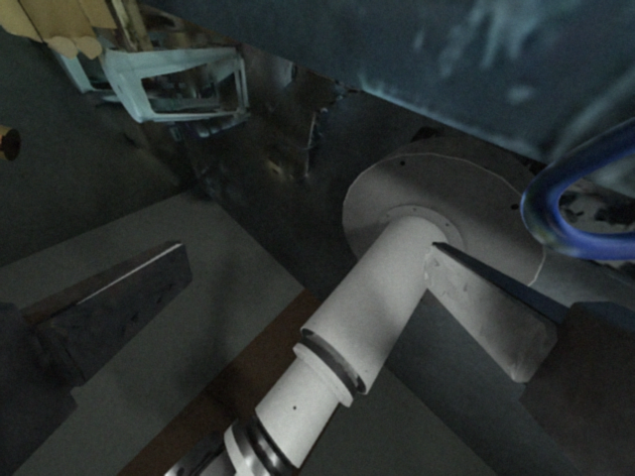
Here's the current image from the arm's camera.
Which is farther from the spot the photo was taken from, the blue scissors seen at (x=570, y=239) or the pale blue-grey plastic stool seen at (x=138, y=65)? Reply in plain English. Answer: Between the pale blue-grey plastic stool seen at (x=138, y=65) and the blue scissors seen at (x=570, y=239), the one that lies farther from the camera is the pale blue-grey plastic stool.
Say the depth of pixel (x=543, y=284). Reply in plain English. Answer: The camera sees pixel (x=543, y=284) at a depth of 74.1cm.
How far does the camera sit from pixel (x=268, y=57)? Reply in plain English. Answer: Pixel (x=268, y=57) appears at a camera distance of 98.0cm.
